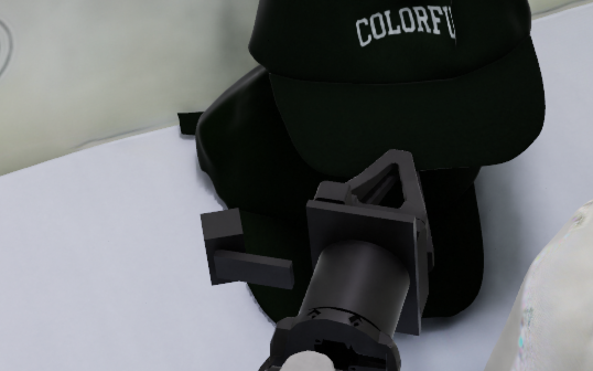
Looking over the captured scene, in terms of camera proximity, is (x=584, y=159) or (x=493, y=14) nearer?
(x=493, y=14)

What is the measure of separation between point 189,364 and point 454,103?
0.26 m

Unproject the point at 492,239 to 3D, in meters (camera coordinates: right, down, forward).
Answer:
(0.143, 0.039, 1.423)

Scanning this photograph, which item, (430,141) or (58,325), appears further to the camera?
(58,325)

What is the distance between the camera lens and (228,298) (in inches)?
54.44

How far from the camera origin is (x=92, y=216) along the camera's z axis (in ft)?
4.71

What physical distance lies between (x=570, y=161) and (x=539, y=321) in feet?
0.94

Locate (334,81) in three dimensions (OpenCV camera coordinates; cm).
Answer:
(2.5, -6.9, 129.7)

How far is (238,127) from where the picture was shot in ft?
4.58

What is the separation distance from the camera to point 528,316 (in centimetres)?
122.2

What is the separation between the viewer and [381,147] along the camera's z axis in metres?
1.25

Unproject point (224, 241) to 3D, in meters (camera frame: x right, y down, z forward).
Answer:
(-0.044, 0.034, 1.182)

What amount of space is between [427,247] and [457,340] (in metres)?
0.18

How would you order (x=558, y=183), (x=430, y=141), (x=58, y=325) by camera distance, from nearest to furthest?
(x=430, y=141) → (x=58, y=325) → (x=558, y=183)

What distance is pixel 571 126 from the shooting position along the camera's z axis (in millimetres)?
1502

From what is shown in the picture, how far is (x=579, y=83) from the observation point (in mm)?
1534

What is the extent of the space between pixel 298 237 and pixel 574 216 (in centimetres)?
23.9

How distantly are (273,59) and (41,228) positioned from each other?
0.23 m

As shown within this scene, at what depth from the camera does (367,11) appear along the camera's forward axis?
128.3 centimetres

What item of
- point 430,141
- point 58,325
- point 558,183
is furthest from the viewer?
point 558,183

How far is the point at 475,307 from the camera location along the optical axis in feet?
4.52

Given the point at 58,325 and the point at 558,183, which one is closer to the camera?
the point at 58,325

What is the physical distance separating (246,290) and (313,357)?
0.31 meters
